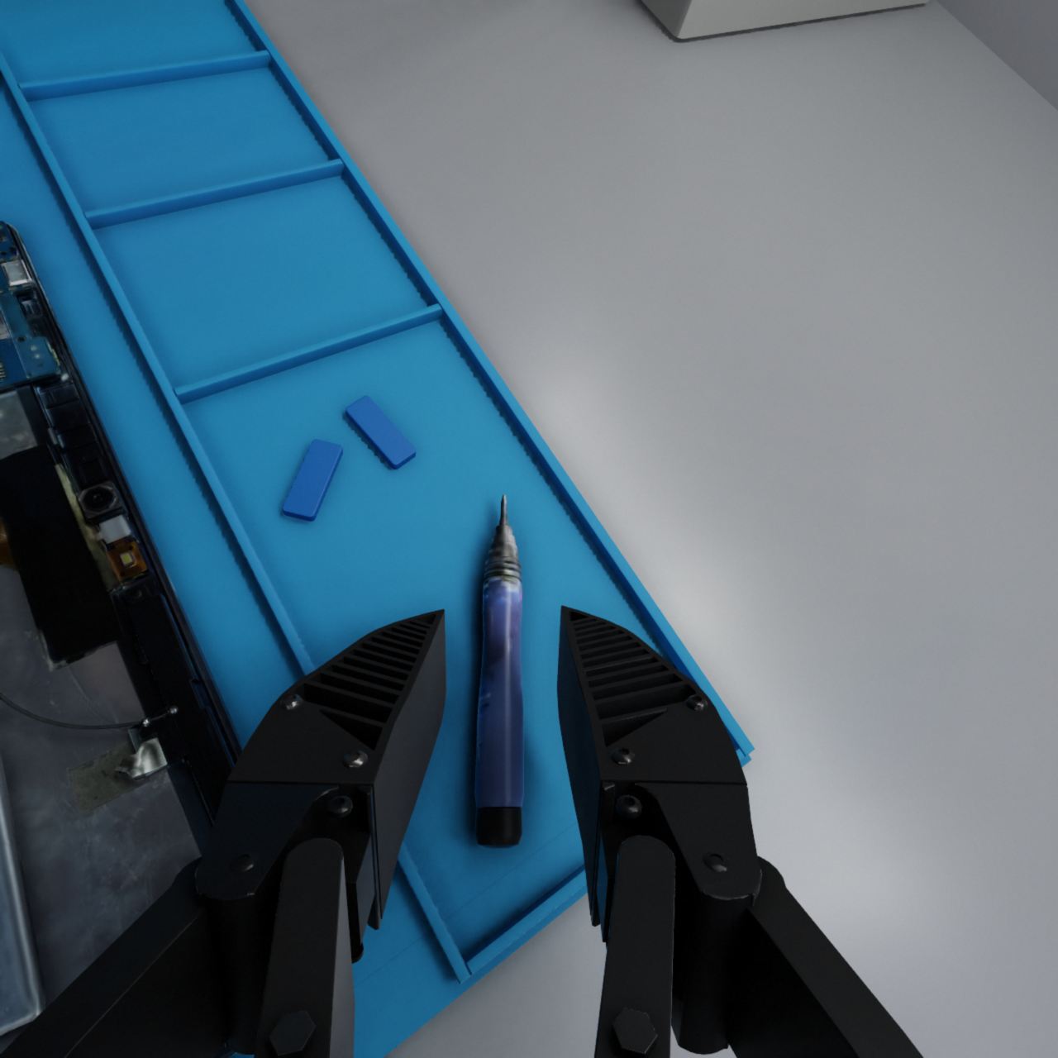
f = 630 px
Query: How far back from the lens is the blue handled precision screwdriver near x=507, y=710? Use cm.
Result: Around 16.0 cm.
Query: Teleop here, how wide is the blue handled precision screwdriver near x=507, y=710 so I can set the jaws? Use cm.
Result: Just about 1.1 cm.
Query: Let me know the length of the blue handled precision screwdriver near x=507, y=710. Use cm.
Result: Probably 8.5 cm.
